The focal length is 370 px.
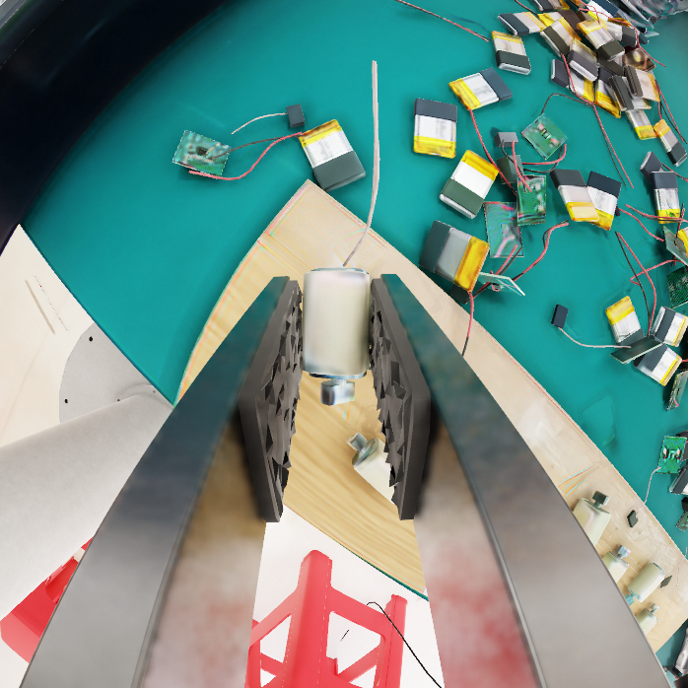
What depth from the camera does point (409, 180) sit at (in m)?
0.160

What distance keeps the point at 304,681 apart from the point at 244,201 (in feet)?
2.807

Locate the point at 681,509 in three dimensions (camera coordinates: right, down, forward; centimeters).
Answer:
(24.3, 11.8, 17.1)

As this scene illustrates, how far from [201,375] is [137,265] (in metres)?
0.151

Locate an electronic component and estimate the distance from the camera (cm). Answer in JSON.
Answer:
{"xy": [461, 267], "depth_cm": 14.3}

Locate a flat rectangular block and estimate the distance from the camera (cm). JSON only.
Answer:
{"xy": [322, 150], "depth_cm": 15.4}

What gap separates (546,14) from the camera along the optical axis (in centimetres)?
14.8

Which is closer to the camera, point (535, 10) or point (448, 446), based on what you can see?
point (448, 446)

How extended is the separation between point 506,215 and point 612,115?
11.8 cm

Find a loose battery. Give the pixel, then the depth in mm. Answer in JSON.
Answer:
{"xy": [488, 84], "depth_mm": 153}

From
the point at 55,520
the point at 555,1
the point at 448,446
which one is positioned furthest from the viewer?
the point at 55,520

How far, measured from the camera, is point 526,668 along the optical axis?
13mm

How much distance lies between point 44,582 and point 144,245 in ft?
3.358

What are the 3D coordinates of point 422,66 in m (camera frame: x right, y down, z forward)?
(0.040, -0.146, 0.156)

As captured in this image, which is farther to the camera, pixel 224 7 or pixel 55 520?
pixel 55 520

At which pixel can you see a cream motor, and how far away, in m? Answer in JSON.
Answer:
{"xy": [344, 291], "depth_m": 0.083}

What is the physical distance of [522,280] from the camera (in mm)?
162

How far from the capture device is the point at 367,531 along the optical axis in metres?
0.159

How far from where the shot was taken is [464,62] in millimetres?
155

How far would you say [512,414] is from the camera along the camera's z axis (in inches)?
6.18

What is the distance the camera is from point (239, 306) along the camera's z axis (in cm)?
15.4
